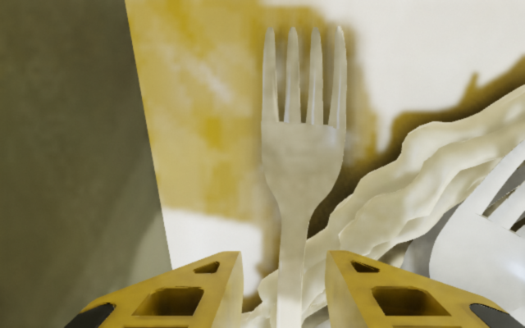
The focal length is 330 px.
**Question:** how far should the hand go to the side and up or down to be in front of the fork at [310, 171]
In centimeters, please. Round it. Use signs: + is right and down.
**Answer:** [1, -2]

**Question:** how far should the hand go to the side and up or down to be in front of point [116, 34]
In centimeters, please. Round it. Positive means right and down.
**Answer:** [-5, -6]

**Question:** how far should the hand go to the side and up or down to be in front of point [123, 52]
In centimeters, please. Round it. Count right and down as positive.
**Answer:** [-5, -5]

**Question:** how far should the hand go to the side and up or down to be in front of point [158, 124]
In centimeters, please. Round it. Positive means right and down.
**Answer:** [-4, -3]

**Question:** How far ahead of the fingertips, along the gripper's axis, is point [123, 52], in centimeters? Round it.
**Answer:** 3

**Question:** how far in front of the tool tip is point [158, 124], along the approach
In centimeters, please. Round it.
**Answer:** 3

**Question:** How far ahead of the fingertips is point [116, 34], measured along the gripper's pointing direction, in centimeters? Round it.
**Answer:** 3

